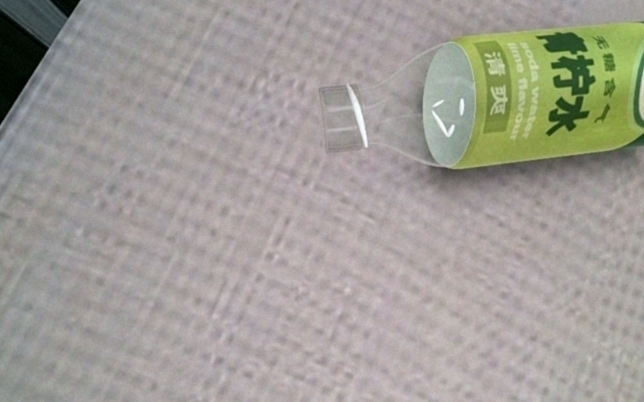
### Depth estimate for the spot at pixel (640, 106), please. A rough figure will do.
13 cm

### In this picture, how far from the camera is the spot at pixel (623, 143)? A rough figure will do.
14 cm

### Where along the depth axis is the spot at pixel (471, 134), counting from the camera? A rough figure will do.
13 cm

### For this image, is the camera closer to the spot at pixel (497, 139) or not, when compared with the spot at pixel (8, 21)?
yes

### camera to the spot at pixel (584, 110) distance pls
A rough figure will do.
12 cm

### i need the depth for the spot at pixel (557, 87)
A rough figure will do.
12 cm

